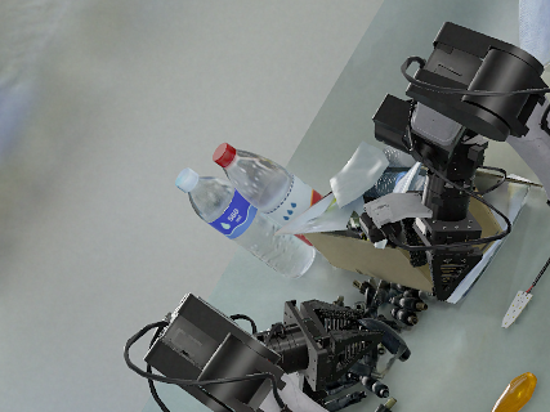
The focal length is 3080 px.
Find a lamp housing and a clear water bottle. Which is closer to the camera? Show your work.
Lamp housing: pixel (392, 337), depth ≈ 373.4 cm
Clear water bottle: pixel (262, 180), depth ≈ 411.6 cm
Comparison: 373.4 < 411.6
Closer to the camera: lamp housing
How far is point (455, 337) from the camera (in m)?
3.861
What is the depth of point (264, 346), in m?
3.354
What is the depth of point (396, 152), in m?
4.000
